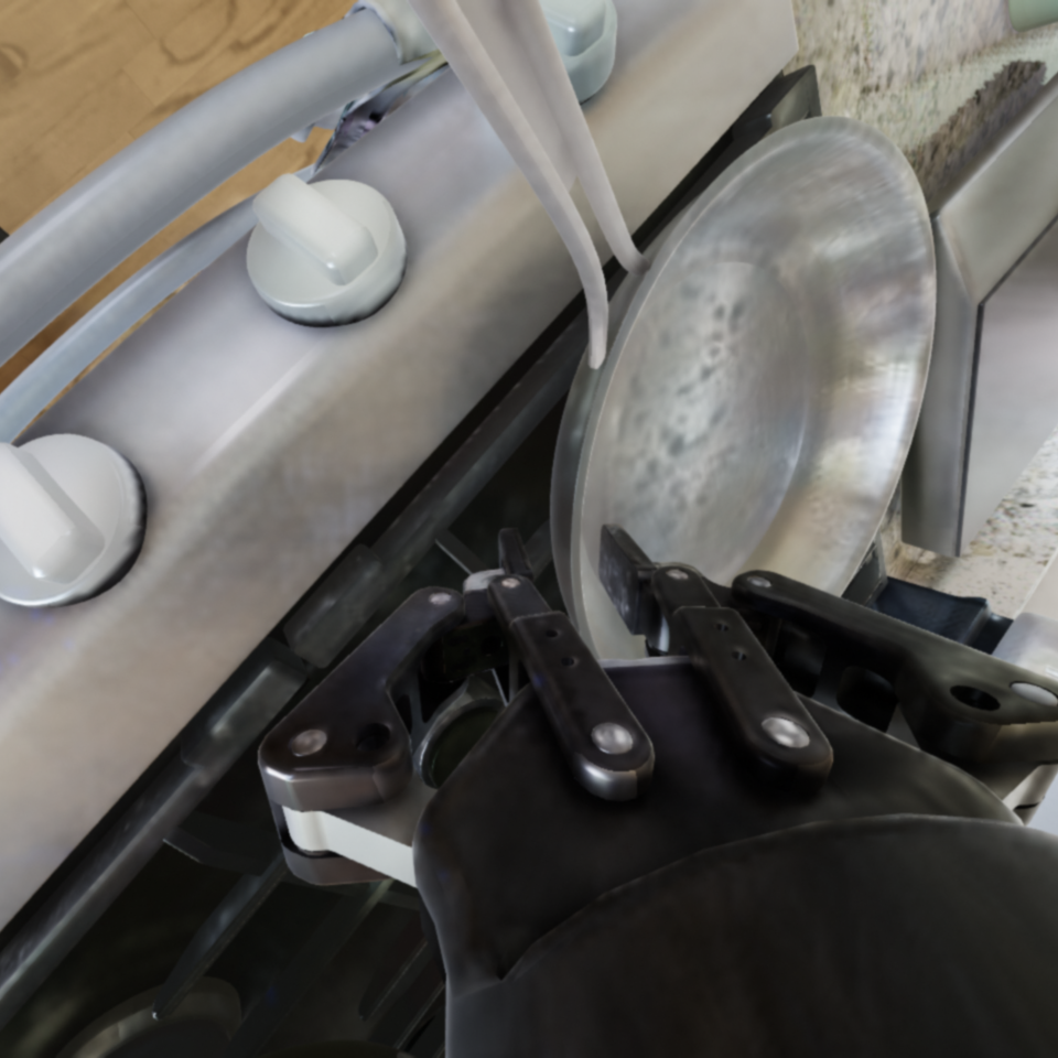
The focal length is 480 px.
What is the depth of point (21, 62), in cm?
70.9
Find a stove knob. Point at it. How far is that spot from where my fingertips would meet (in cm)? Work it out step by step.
Where the fingertips would meet: at (560, 551), depth ≈ 17.0 cm
Stove knob: at (316, 256), depth ≈ 15.7 cm
Forward = object depth - fingertip depth = 15.7 - 17.0 = -1.3 cm
Right of the fingertips ≈ -8.2 cm
Down from the fingertips ≈ -9.7 cm
Distance = √(forward² + right² + down²) = √((-1.3)² + (-8.2)² + (-9.7)²) = 12.8 cm
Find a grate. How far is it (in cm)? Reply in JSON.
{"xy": [197, 832], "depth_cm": 18.5}
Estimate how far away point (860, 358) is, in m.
0.284
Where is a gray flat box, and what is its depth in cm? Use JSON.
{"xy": [1054, 259], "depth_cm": 38.4}
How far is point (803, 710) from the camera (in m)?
0.073
